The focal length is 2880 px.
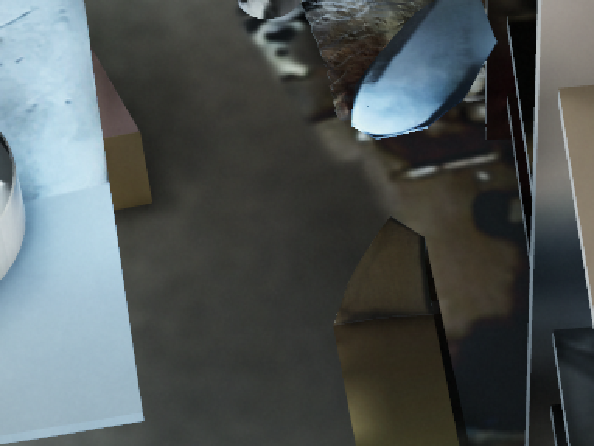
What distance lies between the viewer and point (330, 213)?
3.386 m

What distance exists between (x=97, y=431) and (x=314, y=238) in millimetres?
358

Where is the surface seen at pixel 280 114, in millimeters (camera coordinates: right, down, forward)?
(-20, -132, 3487)

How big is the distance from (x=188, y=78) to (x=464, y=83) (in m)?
0.874

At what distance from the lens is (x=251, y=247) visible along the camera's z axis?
336.0 cm

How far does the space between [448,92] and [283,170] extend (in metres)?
0.753

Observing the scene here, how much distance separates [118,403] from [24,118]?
32.4 centimetres

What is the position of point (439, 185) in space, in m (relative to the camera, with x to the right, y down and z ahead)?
(0.168, -0.044, 3.403)

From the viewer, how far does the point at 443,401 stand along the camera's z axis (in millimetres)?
2953

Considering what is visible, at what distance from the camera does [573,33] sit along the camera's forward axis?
8.518ft

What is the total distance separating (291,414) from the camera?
320.9 cm

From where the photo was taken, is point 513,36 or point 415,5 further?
point 415,5

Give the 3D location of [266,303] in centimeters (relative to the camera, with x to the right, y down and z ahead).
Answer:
(-3.5, 9.3, 330.7)

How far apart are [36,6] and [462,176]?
3.002ft

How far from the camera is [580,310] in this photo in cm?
291.9

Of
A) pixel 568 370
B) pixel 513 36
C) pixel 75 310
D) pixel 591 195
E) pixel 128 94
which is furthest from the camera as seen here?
pixel 128 94

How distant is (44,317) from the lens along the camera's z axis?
7.849 feet

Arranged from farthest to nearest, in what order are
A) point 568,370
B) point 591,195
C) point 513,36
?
point 513,36
point 568,370
point 591,195

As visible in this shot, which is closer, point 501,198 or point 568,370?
point 568,370

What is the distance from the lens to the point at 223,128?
3478 millimetres

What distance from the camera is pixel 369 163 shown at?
3.430m

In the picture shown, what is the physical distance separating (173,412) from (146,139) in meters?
0.406
